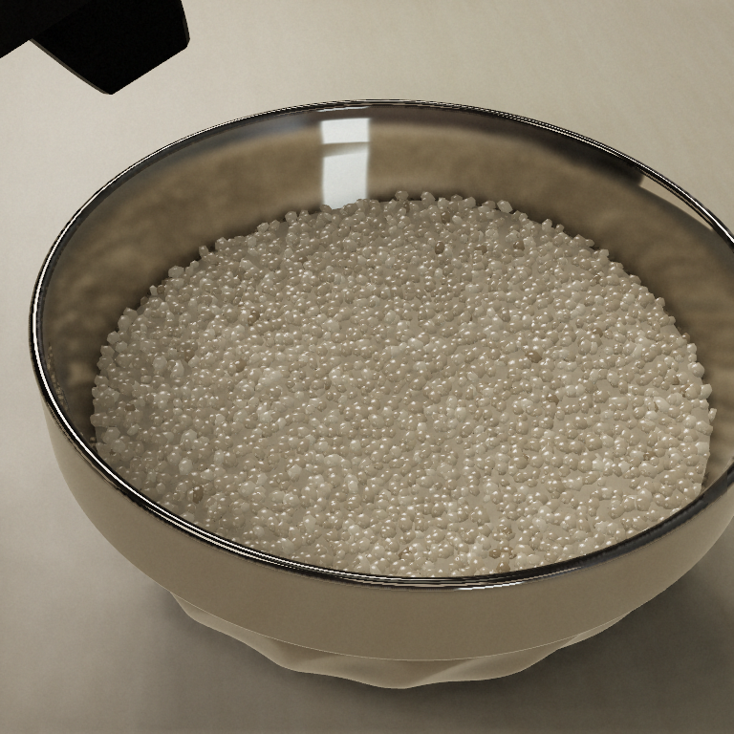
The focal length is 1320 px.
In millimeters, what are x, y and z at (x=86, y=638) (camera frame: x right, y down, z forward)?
(-58, 56, 271)

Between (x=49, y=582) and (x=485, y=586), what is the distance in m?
0.119

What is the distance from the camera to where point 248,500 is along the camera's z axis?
251mm

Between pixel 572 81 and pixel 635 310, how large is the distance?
18.3 cm

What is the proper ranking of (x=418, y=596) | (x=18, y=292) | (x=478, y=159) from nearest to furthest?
(x=418, y=596) < (x=478, y=159) < (x=18, y=292)

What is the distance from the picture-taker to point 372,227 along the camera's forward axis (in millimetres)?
306

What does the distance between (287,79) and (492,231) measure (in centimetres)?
16.3

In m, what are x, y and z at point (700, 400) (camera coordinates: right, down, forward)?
(0.067, 0.007, 0.266)

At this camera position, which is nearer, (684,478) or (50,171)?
(684,478)

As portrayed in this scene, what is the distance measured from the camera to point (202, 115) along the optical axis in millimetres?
422

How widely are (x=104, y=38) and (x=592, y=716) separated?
0.535 ft

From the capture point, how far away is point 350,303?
0.288 metres

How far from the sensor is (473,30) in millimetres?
470

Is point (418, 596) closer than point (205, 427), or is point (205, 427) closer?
point (418, 596)

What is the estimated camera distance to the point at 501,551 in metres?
0.243

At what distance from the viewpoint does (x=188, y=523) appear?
0.678 feet

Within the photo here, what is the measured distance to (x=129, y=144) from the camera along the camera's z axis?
0.408 meters

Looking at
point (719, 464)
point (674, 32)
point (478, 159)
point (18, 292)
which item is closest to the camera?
point (719, 464)

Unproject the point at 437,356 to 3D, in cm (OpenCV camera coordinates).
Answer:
(1.5, -0.2, 27.6)

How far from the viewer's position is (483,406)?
269mm

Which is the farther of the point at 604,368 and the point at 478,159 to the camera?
the point at 478,159

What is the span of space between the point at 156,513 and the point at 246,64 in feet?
0.883

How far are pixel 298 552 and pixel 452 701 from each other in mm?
48
